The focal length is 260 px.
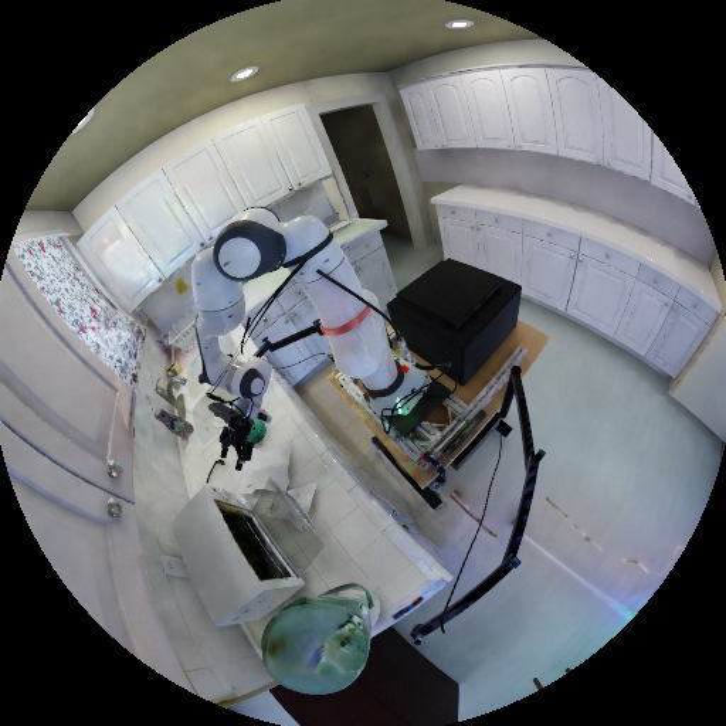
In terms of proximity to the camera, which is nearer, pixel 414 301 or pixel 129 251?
pixel 414 301

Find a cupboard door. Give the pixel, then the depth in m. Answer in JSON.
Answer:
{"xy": [115, 247], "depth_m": 0.988}

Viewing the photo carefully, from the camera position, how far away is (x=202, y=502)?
21.76 inches

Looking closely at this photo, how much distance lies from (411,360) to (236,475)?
0.768 meters

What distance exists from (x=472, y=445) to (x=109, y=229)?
102.82 inches

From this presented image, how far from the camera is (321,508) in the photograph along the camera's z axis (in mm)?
663

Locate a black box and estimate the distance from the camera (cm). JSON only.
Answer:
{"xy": [460, 308], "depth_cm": 76.7}

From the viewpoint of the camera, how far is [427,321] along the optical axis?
0.811 m

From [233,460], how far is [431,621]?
863 mm

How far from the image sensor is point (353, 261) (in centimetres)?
192.9

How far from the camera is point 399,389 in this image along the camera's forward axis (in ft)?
2.501

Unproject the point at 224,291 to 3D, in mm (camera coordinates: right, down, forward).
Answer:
(-263, -136, 426)

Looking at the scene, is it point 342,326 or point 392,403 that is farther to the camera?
point 392,403

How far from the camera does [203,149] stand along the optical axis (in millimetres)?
1039

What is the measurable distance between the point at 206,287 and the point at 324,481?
61.8 centimetres

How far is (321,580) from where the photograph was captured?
0.517 m

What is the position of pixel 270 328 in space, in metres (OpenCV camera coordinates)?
(-0.674, -0.252, 1.765)

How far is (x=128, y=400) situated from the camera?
1.479ft

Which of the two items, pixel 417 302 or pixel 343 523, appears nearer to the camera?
pixel 343 523
